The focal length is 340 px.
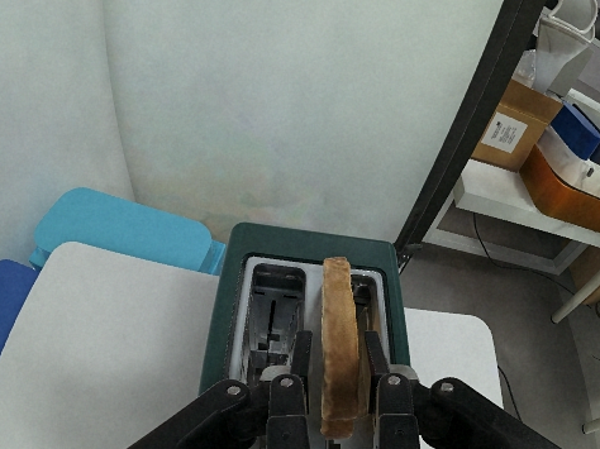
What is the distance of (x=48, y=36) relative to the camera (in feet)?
1.302

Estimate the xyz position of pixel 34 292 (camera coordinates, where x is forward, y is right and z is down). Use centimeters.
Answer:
(33.2, -33.9, 8.5)

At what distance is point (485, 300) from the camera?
1.063 metres

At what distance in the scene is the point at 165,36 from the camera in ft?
1.816

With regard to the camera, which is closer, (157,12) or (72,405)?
(72,405)

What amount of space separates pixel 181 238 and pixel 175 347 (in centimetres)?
17.1

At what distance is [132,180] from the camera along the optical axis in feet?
2.794

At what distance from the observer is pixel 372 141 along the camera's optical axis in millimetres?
676

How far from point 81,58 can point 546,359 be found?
1.579 m

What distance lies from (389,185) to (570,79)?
4.690 ft

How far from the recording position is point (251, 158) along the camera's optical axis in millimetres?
753

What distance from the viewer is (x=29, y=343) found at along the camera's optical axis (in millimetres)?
290

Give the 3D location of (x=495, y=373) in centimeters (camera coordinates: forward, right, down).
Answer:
(34.4, 24.2, 18.9)

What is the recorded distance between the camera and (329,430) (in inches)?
5.92

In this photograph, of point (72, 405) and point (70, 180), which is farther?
point (70, 180)

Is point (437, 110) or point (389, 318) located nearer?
point (389, 318)

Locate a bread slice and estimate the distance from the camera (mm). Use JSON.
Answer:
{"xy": [334, 315], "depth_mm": 151}
